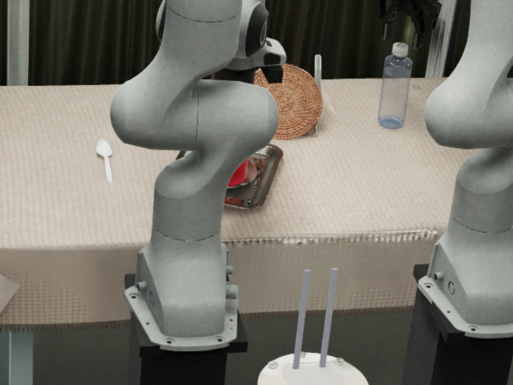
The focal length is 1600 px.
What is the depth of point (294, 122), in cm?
314.5
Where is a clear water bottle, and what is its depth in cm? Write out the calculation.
Position in the image: (391, 107)
Opposite edges: (389, 129), (399, 57)
Size in pixels = sqrt((399 - 389)^2 + (129 - 57)^2) = 73 px
Physical size ≈ 15.0 cm
Depth = focal length * physical size / size in pixels = 1600 * 15.0 / 73 = 328.8 cm
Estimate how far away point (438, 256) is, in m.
2.676
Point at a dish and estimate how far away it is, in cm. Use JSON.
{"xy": [253, 171], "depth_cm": 299.2}
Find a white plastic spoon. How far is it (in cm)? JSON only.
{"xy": [104, 146], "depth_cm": 302.6}
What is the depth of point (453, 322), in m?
2.610
